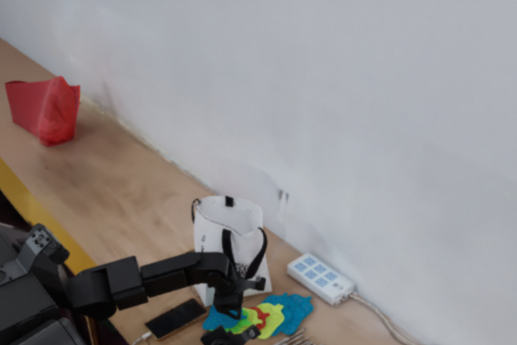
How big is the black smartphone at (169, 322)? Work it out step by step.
Physical span: about 17.1 cm
Endpoints: (150, 333), (202, 305)
Apparent span = sqrt((202 - 150)^2 + (333 - 305)^2) = 59 px
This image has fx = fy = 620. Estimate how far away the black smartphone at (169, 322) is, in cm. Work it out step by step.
Distance from the camera = focal length * physical span / apparent span = 620 * 17.1 / 59 = 179.7 cm
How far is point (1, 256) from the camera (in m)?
1.14
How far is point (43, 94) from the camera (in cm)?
258.5
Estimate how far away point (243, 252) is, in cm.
164.1
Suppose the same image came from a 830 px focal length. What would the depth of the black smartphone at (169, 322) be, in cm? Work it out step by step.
Distance from the camera = focal length * physical span / apparent span = 830 * 17.1 / 59 = 240.6 cm
